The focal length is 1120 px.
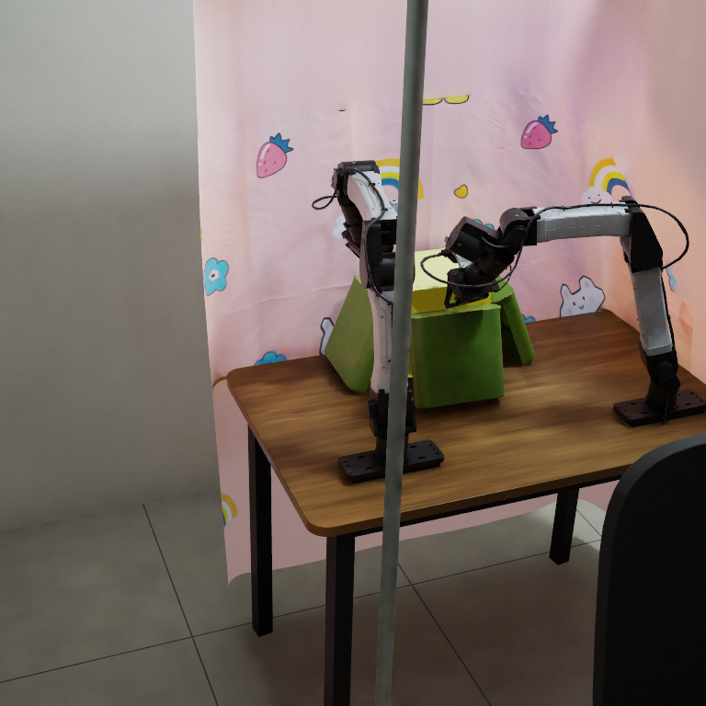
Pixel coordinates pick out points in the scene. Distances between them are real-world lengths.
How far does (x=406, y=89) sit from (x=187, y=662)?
6.026 ft

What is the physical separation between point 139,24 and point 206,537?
139.6cm

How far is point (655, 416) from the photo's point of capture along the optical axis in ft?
7.65

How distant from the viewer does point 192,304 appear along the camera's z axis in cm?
305.9

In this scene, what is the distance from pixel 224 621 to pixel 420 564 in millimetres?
567

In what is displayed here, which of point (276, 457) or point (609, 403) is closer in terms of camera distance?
point (276, 457)

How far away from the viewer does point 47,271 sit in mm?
2866

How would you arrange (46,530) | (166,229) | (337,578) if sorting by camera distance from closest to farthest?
(337,578)
(166,229)
(46,530)

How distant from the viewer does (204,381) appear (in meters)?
3.18

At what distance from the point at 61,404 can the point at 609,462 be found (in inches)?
61.09

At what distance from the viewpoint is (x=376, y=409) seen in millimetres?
2108

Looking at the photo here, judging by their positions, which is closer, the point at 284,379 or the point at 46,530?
the point at 284,379

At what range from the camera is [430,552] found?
3127 millimetres

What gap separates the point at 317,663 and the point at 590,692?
2.159ft

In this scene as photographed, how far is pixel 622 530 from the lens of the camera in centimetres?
157.0

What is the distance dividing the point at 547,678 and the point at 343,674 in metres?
0.71

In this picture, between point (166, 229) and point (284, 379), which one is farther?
point (166, 229)

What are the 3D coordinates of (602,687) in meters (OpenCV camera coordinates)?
(0.368, 0.493, 1.653)

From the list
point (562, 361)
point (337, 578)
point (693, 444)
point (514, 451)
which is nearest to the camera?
point (693, 444)

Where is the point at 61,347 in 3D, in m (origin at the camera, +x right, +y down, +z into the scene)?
(-0.775, -0.016, 2.974)

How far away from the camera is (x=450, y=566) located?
307.3 centimetres

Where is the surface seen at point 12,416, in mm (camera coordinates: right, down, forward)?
(-916, 172, 3015)

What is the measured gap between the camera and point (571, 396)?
2432 mm
